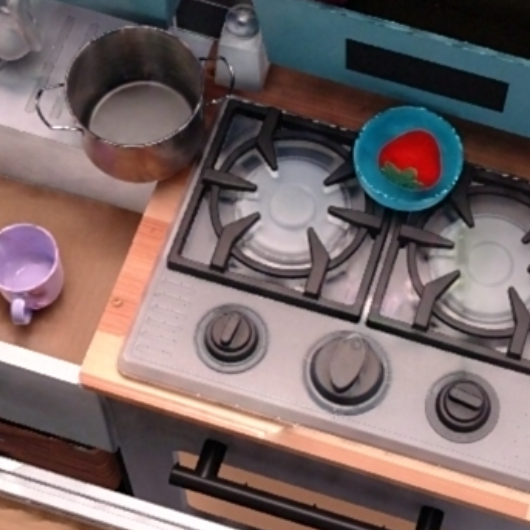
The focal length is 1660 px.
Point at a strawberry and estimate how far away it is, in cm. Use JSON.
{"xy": [408, 152], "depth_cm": 111.3}
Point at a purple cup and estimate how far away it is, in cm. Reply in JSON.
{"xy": [30, 254], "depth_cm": 121.7}
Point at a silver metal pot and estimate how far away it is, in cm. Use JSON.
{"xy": [119, 73], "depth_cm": 118.9}
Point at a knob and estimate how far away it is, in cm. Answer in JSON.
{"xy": [357, 371], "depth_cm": 107.5}
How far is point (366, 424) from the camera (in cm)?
108.2
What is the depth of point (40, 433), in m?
1.312
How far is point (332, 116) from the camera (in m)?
1.198
